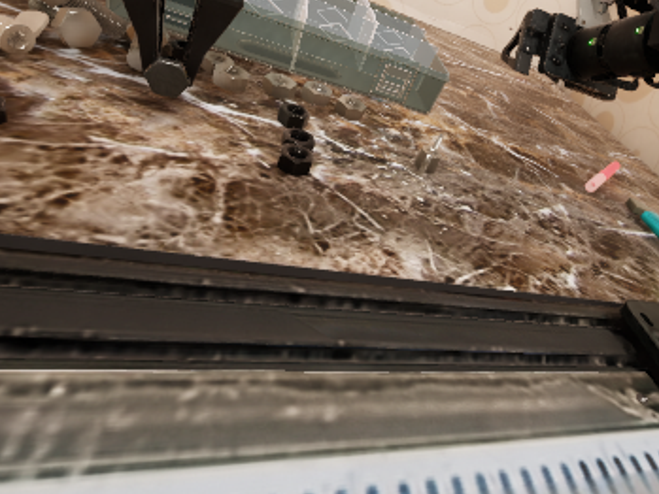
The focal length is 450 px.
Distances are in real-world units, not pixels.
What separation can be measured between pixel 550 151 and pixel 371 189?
0.31 metres

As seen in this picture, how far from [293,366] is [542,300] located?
0.17 metres

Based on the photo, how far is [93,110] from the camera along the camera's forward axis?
0.961ft

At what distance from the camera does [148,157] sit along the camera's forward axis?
0.28 metres

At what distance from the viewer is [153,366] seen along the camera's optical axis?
0.19 metres

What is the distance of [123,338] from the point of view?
0.642 ft

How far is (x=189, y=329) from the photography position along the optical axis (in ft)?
0.67

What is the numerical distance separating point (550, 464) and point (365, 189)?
19.6 centimetres

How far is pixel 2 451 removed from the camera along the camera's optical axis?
15.6 cm

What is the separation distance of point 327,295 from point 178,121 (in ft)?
0.52

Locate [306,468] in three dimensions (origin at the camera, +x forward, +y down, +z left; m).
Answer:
(0.167, 0.073, 0.004)

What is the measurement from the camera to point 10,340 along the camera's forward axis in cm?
19.3

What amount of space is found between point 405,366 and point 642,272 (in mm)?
268

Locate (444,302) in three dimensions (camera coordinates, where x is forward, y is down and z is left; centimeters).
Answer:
(25.3, 3.1, -6.9)

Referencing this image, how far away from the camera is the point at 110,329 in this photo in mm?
197

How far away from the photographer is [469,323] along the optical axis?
245 mm

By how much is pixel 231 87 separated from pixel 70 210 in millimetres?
168

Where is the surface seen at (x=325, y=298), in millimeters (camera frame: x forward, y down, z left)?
(241, 25, -2)
